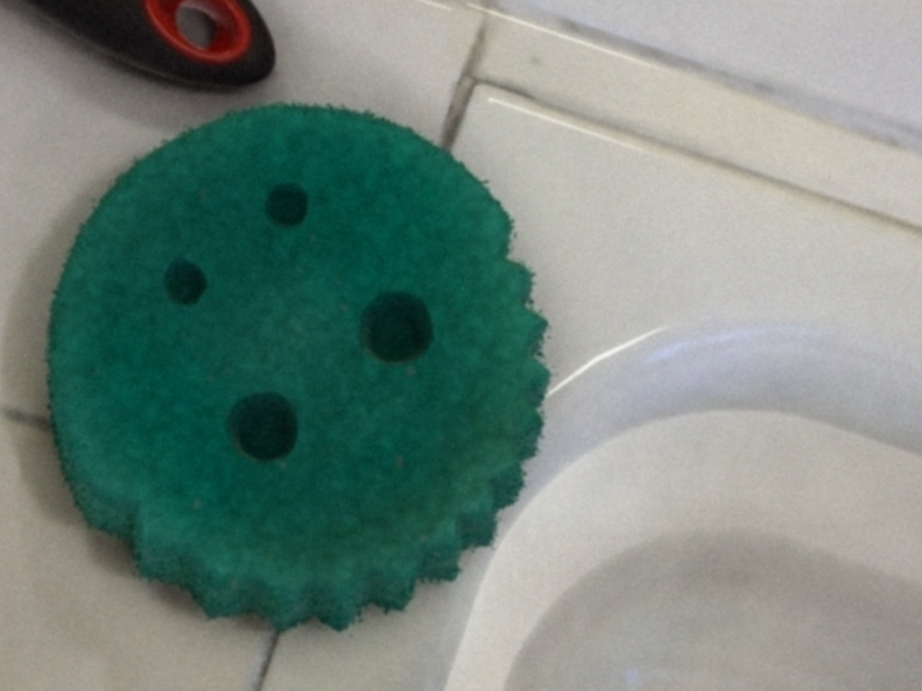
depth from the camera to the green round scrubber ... 1019 millimeters
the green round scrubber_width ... 98 millimeters
